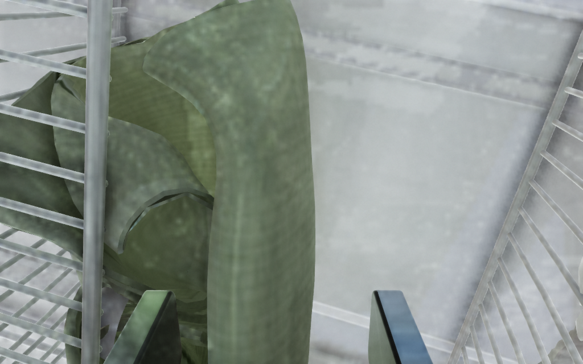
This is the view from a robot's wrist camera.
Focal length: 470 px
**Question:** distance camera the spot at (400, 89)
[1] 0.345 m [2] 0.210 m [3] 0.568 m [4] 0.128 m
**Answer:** 2

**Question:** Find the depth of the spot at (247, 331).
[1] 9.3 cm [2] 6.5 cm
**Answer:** 1

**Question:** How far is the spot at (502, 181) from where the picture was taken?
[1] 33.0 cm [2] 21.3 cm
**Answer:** 2

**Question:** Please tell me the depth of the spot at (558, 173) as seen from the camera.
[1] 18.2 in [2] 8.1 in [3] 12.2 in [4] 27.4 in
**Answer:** 2

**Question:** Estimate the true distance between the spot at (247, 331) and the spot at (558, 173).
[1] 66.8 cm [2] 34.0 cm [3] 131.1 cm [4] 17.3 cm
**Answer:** 4

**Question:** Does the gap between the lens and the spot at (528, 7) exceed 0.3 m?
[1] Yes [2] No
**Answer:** 2

